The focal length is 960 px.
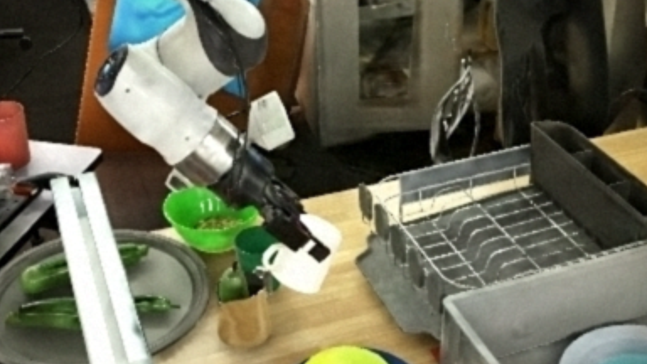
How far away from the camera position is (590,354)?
4.177 ft

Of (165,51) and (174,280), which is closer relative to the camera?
(165,51)

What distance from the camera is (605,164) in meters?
1.458

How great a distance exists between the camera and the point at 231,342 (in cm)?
133.1

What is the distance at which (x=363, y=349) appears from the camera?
4.037 ft

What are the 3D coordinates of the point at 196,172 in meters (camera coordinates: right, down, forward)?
(-0.152, -0.011, 1.165)

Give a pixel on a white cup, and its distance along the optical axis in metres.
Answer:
(288, 262), 1.245 metres

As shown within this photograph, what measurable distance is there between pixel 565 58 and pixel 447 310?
1.075 meters

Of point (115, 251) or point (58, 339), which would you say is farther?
point (58, 339)

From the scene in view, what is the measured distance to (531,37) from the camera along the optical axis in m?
2.173

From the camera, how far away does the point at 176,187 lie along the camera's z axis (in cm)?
123.7

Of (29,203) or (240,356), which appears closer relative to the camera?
(240,356)

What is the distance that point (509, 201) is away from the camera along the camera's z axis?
154.5cm

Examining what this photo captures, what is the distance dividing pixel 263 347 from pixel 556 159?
54.7 cm

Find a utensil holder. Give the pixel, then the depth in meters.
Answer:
(558, 167), 1.492 meters

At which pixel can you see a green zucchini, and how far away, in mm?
(31, 282), 1436 mm

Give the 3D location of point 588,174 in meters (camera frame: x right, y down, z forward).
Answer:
(0.397, -0.012, 1.410)

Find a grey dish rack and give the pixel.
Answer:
[469, 176]

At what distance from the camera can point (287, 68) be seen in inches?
125.52

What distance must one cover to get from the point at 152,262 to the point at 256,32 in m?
0.513

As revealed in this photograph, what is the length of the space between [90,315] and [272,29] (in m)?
2.488
